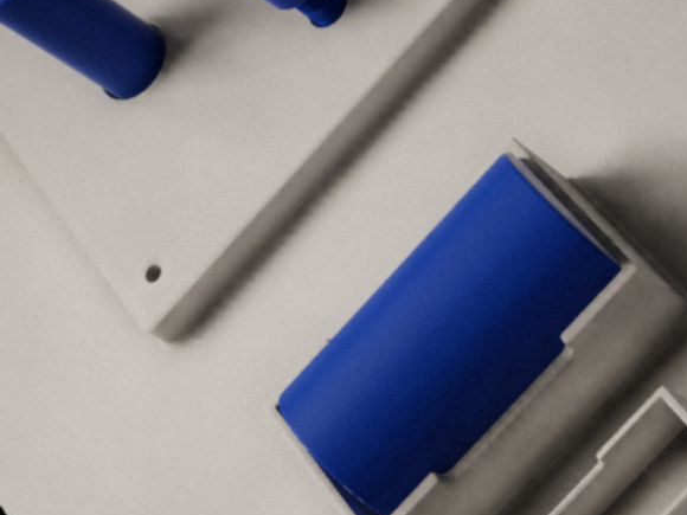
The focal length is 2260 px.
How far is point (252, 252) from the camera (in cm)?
44.1
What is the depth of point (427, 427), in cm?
37.4
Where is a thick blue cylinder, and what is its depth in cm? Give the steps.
Pixel: (448, 373)
Endpoints: (329, 472), (569, 212)
Span in the image = √((569 − 329)² + (472 − 212)²) = 354 px
Physical span ≈ 5.9 cm
Depth = focal length × physical span ÷ span in the image = 2260 × 5.9 ÷ 354 = 37.7 cm
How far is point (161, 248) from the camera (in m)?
0.446
